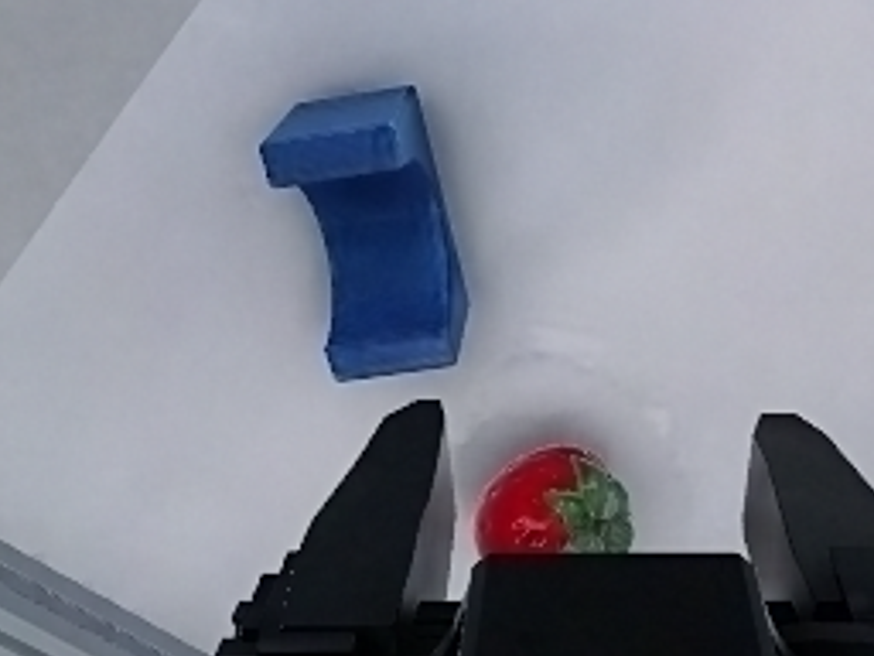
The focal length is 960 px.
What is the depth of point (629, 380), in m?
0.259
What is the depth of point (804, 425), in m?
0.161
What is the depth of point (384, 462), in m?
0.146
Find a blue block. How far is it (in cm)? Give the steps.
Position in the image: (363, 193)
Edges: (332, 99), (401, 371)
Apparent size = √((401 - 332)² + (371 - 99)²) = 281 px
Real size ≈ 6.4 cm
Distance = focal length × real size / apparent size = 960 × 6.4 / 281 = 21.9 cm
